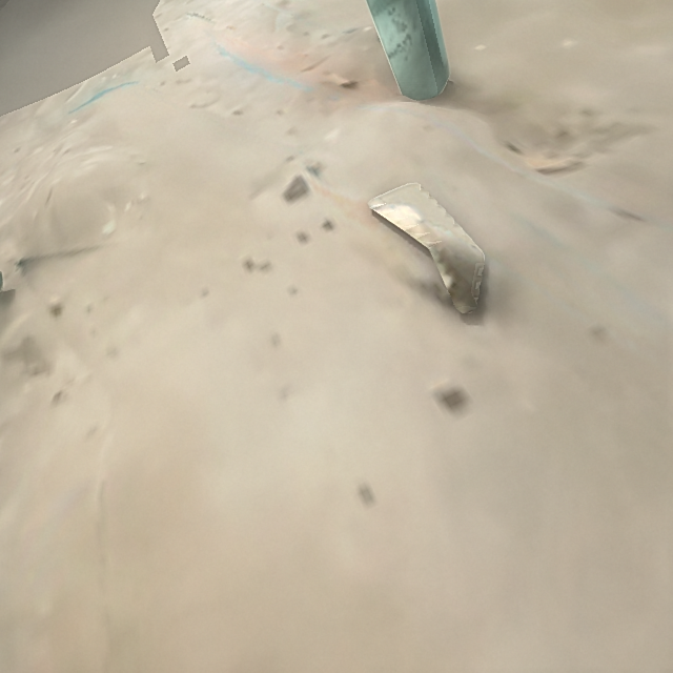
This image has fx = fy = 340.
**Question:** What is the depth value of the teal seat at [420, 67]?
**Answer:** around 23.5 centimetres

**Question:** What is the depth value of the small beige bent strip at [449, 237]?
**Answer:** around 16.6 centimetres

**Question:** What is the depth value of the surface at [393, 66]?
**Answer:** around 24.6 centimetres

**Question:** What is the depth value of the surface at [406, 93]?
**Answer:** around 25.7 centimetres

**Question:** What is the depth value of the surface at [425, 233]?
**Answer:** around 17.2 centimetres

**Question:** What is the depth value of the surface at [478, 282]?
**Answer:** around 15.5 centimetres

**Question:** If I drew a straight line from the surface at [384, 20] to the teal seat at [420, 67], how long would it be?
**Answer:** around 3.6 centimetres

**Question:** Estimate depth: the surface at [447, 258].
**Answer:** around 16.3 centimetres

